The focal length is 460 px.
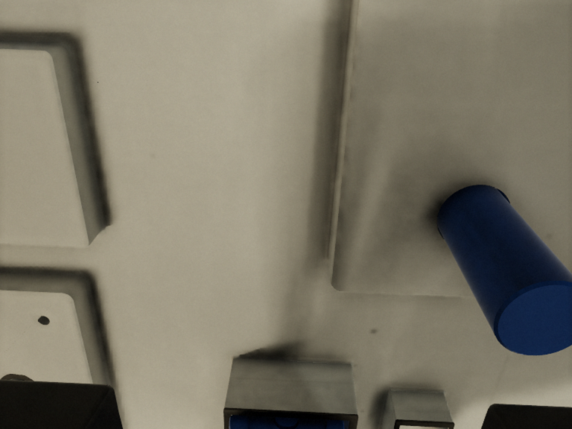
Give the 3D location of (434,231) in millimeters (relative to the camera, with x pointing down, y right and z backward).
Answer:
(4, 36, -110)

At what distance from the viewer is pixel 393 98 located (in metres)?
0.10

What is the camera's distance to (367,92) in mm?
95

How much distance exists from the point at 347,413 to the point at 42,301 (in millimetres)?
93

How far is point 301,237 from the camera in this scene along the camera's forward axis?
12.8cm

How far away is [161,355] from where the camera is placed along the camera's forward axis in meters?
0.15

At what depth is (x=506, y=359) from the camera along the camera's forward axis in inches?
5.78

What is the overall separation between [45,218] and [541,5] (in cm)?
12.1

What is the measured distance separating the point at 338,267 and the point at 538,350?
1.92 inches

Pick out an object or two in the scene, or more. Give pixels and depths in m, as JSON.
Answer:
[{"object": "blue peg", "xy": [511, 298], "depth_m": 0.074}]

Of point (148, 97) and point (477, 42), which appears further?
point (148, 97)

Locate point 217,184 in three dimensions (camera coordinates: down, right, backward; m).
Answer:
(-0.008, -0.018, -0.121)

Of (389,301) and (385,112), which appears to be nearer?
(385,112)

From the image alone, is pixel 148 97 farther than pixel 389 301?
No

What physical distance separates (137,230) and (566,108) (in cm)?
10.9

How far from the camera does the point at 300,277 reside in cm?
13.4

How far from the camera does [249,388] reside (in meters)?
0.14

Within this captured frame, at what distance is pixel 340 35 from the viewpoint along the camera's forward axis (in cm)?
10.3
